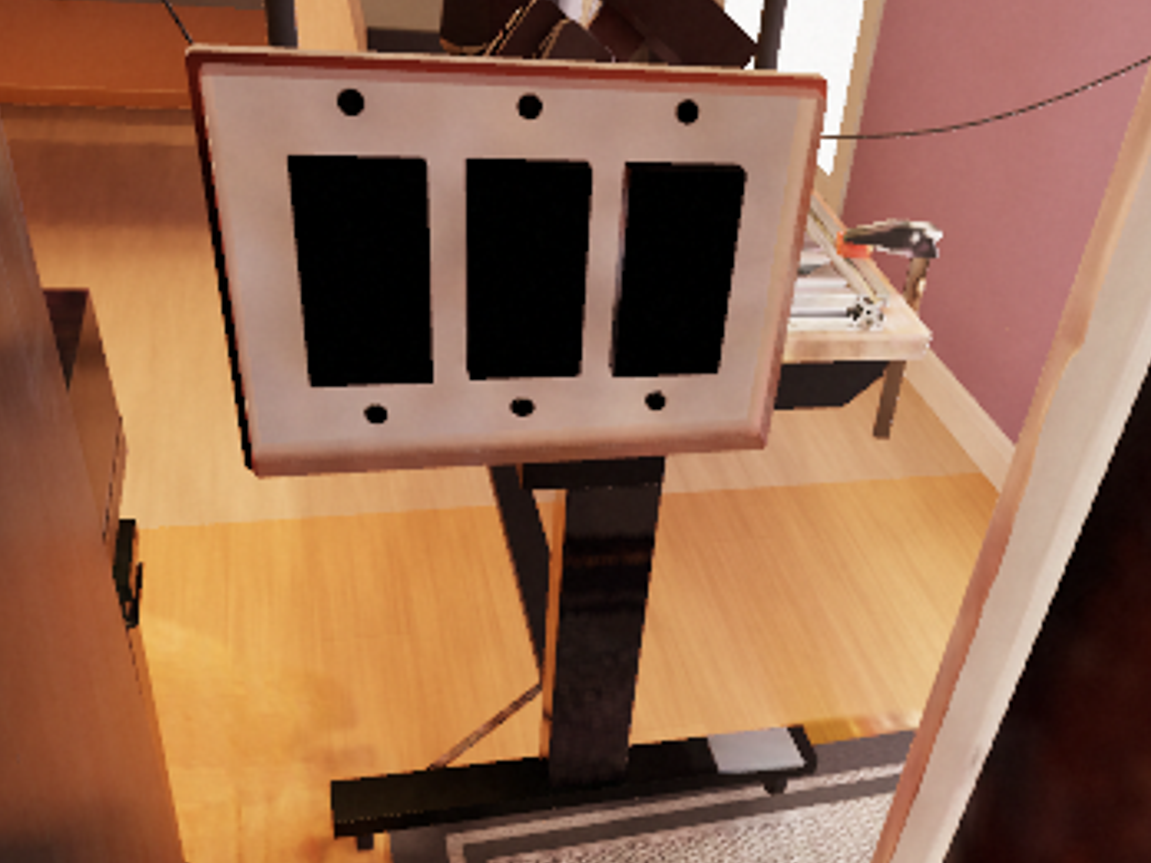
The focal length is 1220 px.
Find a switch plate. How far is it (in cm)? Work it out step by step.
Location: (382, 315)
Edges: (215, 260), (796, 286)
Apparent span = sqrt((796 - 215)^2 + (286 - 260)^2) = 582 px
Actual span ≈ 17.4 cm
Distance = focal length * actual span / apparent span = 1220 * 17.4 / 582 = 36.5 cm
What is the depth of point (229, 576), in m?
1.96
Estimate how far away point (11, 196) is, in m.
0.65
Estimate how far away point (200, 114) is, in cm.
30.4
